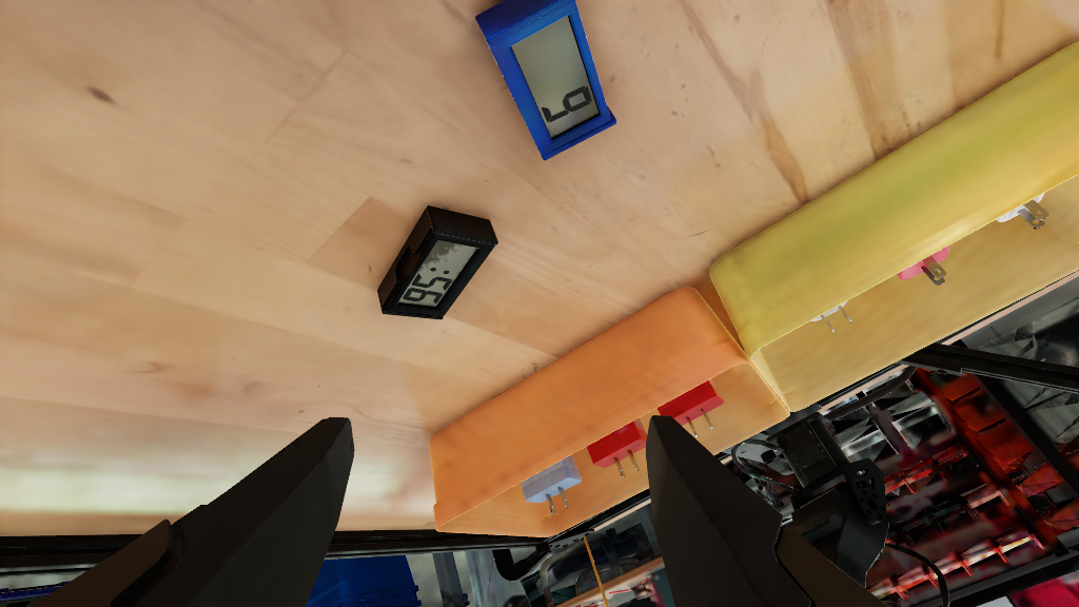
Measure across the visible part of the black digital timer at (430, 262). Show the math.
Real size ≈ 3.6 cm
Opposite edges: (402, 246), (466, 284)
Size in the image = √((466 - 402)² + (284 - 246)²) = 74 px
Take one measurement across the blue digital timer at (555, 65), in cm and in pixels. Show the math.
Real size ≈ 3.2 cm
Opposite edges: (508, 88), (589, 49)
Size in the image = √((589 - 508)² + (88 - 49)²) = 90 px
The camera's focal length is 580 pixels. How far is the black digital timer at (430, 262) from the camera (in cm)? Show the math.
Distance = focal length · real size / size in the image = 580 · 3.6 / 74 = 28.2 cm
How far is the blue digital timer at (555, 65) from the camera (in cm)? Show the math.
Distance = focal length · real size / size in the image = 580 · 3.2 / 90 = 20.6 cm
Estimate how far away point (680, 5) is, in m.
0.22
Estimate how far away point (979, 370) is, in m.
0.56
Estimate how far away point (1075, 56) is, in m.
0.31
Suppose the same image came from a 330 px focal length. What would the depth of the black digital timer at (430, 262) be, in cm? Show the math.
Distance = focal length · real size / size in the image = 330 · 3.6 / 74 = 16.1 cm
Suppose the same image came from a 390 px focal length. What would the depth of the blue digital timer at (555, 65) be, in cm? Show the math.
Distance = focal length · real size / size in the image = 390 · 3.2 / 90 = 13.9 cm
